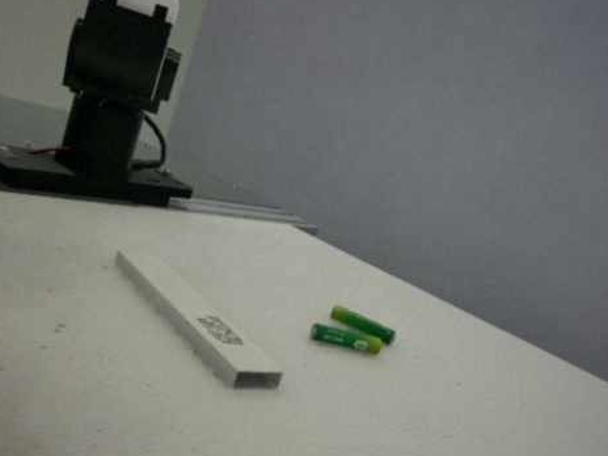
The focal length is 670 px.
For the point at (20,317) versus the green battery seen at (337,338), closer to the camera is the point at (20,317).
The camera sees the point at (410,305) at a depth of 565 mm.
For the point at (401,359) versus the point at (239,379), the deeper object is the point at (401,359).
